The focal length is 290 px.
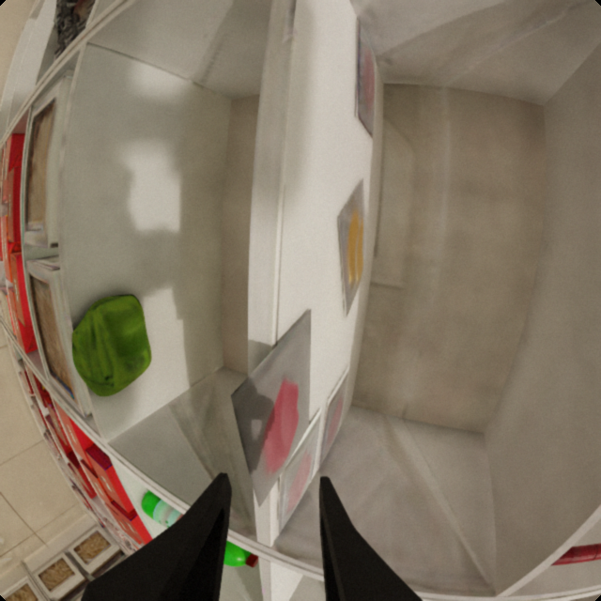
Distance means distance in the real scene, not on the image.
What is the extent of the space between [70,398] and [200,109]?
48.8cm

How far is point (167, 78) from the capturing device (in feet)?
0.911

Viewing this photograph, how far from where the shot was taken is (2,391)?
60.1 cm

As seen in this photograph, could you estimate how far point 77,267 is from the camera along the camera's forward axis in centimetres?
24.5

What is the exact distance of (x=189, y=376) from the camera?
450 millimetres

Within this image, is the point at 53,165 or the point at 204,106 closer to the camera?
the point at 53,165

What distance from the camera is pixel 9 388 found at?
632 mm

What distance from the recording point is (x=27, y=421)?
69.3 centimetres

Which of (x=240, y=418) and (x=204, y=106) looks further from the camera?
(x=204, y=106)

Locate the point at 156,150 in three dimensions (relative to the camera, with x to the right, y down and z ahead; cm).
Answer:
(-18.5, -19.2, 30.6)

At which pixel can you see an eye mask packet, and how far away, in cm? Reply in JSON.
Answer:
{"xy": [357, 208], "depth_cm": 23.8}

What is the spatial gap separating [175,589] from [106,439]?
358mm

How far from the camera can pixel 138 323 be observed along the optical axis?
0.304 metres

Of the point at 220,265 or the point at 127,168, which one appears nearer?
the point at 127,168

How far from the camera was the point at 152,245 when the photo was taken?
341 millimetres

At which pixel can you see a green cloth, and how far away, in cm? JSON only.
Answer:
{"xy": [108, 341], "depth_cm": 26.4}

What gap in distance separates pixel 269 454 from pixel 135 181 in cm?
32.7

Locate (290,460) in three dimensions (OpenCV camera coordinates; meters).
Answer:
(-0.007, 0.119, 0.194)

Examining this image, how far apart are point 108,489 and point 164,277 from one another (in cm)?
46.9
